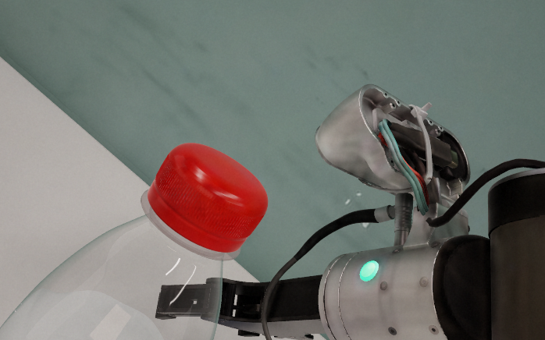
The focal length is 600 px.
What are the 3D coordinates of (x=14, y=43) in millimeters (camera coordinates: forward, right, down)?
(735, -315, -155)

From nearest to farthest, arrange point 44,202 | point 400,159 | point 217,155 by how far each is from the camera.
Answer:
1. point 217,155
2. point 400,159
3. point 44,202

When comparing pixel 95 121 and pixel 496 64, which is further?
pixel 95 121

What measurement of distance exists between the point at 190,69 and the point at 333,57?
6.35 inches

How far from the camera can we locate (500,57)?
546mm

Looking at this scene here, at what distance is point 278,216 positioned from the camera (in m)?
0.633

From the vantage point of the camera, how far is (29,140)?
1.991ft

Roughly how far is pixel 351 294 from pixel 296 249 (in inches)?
12.81

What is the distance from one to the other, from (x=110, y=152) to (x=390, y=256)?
0.474m

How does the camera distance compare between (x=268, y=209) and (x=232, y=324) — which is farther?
(x=268, y=209)

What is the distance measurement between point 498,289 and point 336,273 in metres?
0.093

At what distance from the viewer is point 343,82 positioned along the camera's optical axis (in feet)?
1.962

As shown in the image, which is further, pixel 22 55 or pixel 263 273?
pixel 22 55

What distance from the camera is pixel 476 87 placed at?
1.822 ft

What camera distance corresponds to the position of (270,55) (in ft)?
2.042

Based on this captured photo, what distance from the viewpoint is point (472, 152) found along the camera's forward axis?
0.561 meters

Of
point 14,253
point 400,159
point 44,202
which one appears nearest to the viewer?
point 400,159

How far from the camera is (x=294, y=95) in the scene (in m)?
0.617

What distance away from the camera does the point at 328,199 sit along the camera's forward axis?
2.009 feet

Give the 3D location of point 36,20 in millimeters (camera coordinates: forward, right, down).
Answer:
(721, -283, -179)

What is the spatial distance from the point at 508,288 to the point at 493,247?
23 mm

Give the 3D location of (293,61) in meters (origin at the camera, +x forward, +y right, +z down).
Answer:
(0.614, 0.021, -0.111)

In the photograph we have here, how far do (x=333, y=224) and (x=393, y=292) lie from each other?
0.081 metres
